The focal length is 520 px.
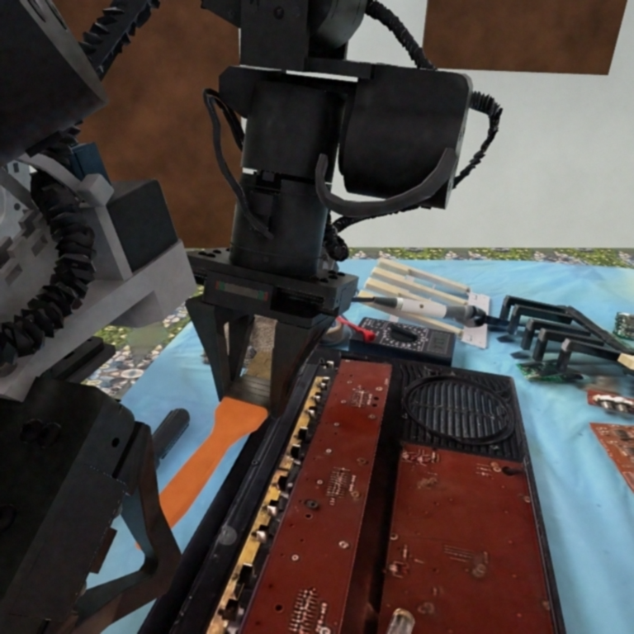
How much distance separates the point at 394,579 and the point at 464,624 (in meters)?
0.047

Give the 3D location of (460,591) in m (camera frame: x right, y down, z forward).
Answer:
(0.090, 0.172, 0.325)

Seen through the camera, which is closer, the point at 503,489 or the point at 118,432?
the point at 118,432

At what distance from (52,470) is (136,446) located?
0.033 metres

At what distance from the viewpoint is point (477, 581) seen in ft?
1.089

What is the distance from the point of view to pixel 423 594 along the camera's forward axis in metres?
0.322

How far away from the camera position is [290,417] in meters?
0.462

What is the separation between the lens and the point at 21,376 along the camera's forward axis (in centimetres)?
13.0

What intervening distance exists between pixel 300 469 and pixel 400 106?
0.855ft

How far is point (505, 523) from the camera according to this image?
375 mm

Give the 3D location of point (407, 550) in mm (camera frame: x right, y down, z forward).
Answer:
(61, 158, 351)

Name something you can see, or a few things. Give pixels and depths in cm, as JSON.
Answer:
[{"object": "green board", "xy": [541, 371], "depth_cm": 56.5}, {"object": "small red circuit board", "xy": [605, 403], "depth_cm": 51.2}, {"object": "black screwdriver", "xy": [178, 425], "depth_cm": 44.5}, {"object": "orange handled paint brush", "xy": [240, 413], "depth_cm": 33.0}]

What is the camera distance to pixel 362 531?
370mm

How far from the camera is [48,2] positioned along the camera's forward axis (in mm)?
85

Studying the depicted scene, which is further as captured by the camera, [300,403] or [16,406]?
[300,403]

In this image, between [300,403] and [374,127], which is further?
[300,403]

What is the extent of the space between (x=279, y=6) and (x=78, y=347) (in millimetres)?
429

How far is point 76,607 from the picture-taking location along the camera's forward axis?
14.9 centimetres
